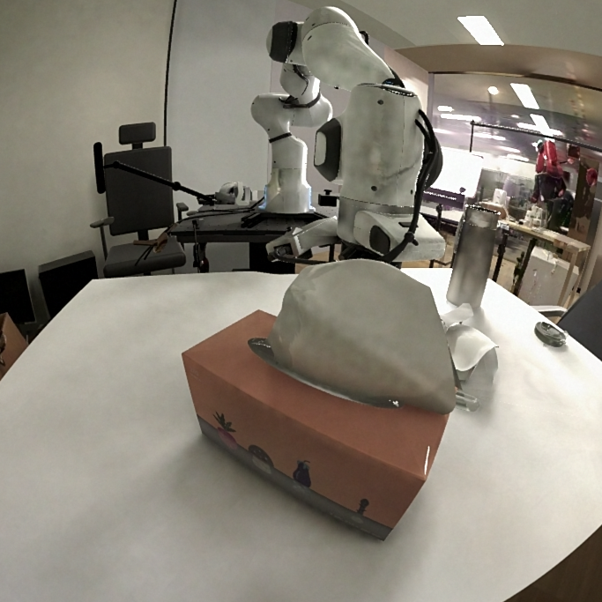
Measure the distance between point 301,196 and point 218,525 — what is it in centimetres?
88.3

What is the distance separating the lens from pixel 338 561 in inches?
7.84

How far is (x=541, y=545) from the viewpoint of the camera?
169 mm

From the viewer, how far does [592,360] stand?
0.439 metres

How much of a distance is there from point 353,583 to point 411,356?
0.672 ft

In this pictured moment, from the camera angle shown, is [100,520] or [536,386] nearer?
[100,520]

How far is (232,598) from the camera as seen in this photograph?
16.1cm

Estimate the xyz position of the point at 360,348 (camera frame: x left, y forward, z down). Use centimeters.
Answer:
(-3.9, 19.6, 3.1)

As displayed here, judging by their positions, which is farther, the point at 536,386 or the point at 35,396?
the point at 536,386

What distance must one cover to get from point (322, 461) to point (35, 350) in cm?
57.1

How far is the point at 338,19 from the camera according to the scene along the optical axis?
36.0 cm

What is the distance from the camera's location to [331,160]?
32.3 cm

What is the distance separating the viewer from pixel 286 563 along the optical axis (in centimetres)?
19.7

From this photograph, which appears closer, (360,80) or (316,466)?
(316,466)

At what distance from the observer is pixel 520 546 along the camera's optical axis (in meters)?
0.177

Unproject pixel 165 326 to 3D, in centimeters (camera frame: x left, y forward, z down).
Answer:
(25.7, 53.9, 4.8)

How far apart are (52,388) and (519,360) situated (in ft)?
2.636
